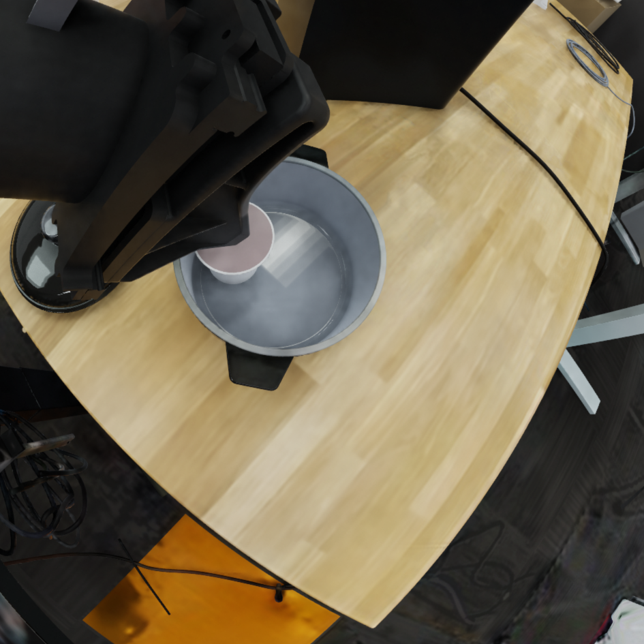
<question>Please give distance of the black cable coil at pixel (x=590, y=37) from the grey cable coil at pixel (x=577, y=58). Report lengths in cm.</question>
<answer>37.5</answer>
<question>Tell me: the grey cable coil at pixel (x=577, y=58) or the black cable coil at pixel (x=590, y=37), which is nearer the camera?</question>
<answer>grey cable coil</answer>
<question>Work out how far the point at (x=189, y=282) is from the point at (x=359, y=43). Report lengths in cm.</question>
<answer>23.2</answer>
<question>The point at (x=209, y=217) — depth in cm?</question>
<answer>13.6</answer>
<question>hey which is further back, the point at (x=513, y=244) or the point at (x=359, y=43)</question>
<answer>point at (x=513, y=244)</answer>
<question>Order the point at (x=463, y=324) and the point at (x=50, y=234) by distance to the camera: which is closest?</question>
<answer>point at (x=50, y=234)</answer>
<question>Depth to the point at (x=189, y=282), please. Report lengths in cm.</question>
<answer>22.0</answer>
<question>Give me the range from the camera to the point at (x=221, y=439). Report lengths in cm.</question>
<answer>22.7</answer>
